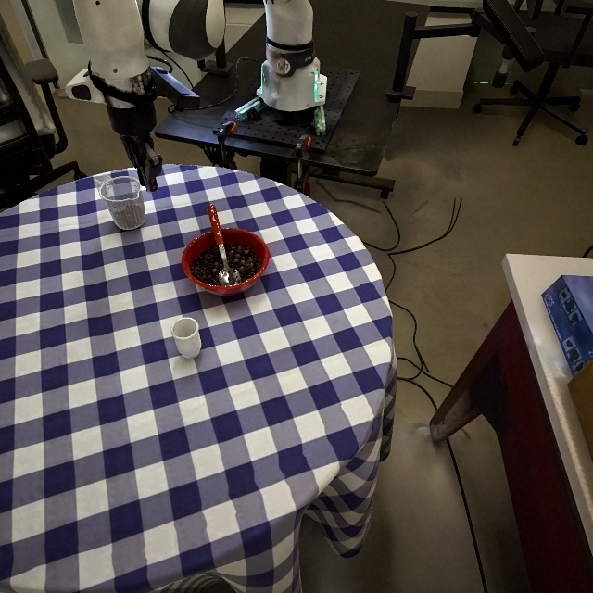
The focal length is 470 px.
Operator: Checking: how far is the red-handled spoon @ 217,234 from my camera right now? [inches] Answer in a sentence.
Robot: The red-handled spoon @ 217,234 has a depth from the camera of 36.3 in.
Operator: which one is more distant the white cup-shaped container @ 186,332 or the red bowl @ 237,238
Answer in a sentence.
Robot: Between the white cup-shaped container @ 186,332 and the red bowl @ 237,238, the greater distance from the camera belongs to the red bowl.
Operator: closer to camera: the clear measuring cup @ 128,215 or the blue box @ 578,362? Answer in a sentence.
Robot: Of the clear measuring cup @ 128,215 and the blue box @ 578,362, the shallower in depth is the blue box.
Operator: How far back from the lens is the spot at pixel 408,183? [inches] Answer in a sentence.
Robot: Looking through the camera, the spot at pixel 408,183 is about 92.8 in away.
Operator: What's the distance from my viewpoint to the spot at pixel 377,388? [inches] Answer in a sentence.
Robot: The photo places the spot at pixel 377,388 at a depth of 30.6 in.
Operator: How far is it from the red bowl @ 237,238 over to the white cup-shaped container @ 186,332? [inches] Answer in a sentence.
Robot: The real-world distance between the red bowl @ 237,238 and the white cup-shaped container @ 186,332 is approximately 9.4 in.
Operator: Next: the spot at pixel 311,529 or the spot at pixel 144,463, which is closer to the camera? Answer in a sentence.
Robot: In this photo, of the spot at pixel 311,529 and the spot at pixel 144,463, the one closer to the camera is the spot at pixel 144,463.
